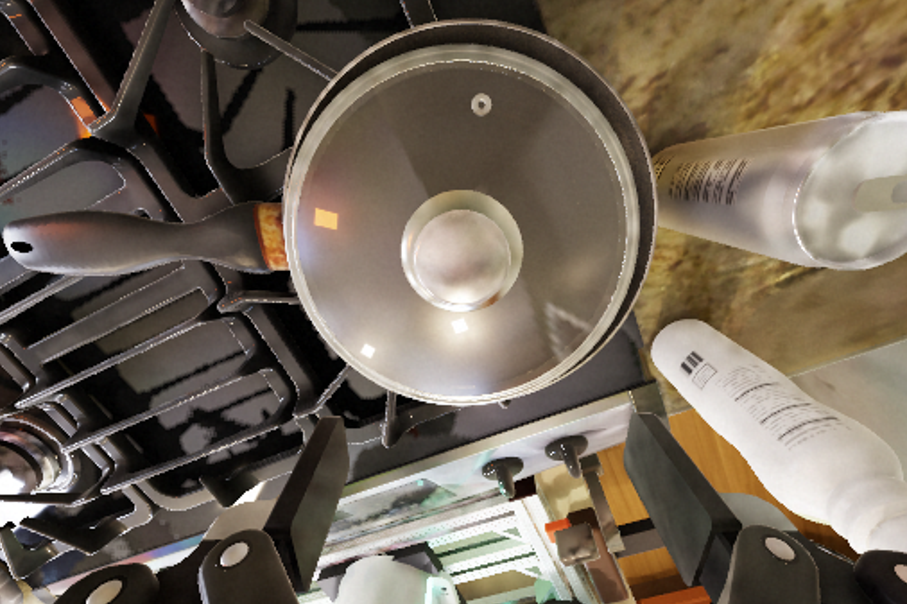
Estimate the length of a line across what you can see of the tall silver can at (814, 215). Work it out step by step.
Actual size ~ 5.8 cm
Edges: (798, 124), (824, 267)
Apparent size = sqrt((824 - 798)**2 + (267 - 124)**2) = 145 px
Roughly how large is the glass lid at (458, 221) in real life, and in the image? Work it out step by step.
Actual size ~ 18.9 cm
Edges: (335, 98), (587, 351)
Apparent size = sqrt((587 - 335)**2 + (351 - 98)**2) = 357 px
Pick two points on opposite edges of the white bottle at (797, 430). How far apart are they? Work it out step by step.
Actual size ~ 5.1 cm
Edges: (763, 484), (817, 401)
Apparent size = sqrt((817 - 763)**2 + (484 - 401)**2) = 99 px
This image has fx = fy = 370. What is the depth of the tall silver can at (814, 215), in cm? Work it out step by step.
Distance from the camera = focal length * actual size / apparent size = 370 * 5.8 / 145 = 14.8 cm
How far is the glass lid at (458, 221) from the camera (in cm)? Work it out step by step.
Distance from the camera = focal length * actual size / apparent size = 370 * 18.9 / 357 = 19.6 cm
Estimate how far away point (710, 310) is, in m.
0.307
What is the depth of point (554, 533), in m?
0.461
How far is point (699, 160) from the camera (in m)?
0.199
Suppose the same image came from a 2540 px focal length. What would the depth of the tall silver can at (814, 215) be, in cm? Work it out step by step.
Distance from the camera = focal length * actual size / apparent size = 2540 * 5.8 / 145 = 101.6 cm
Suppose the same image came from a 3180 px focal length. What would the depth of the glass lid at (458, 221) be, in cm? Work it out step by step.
Distance from the camera = focal length * actual size / apparent size = 3180 * 18.9 / 357 = 168.4 cm
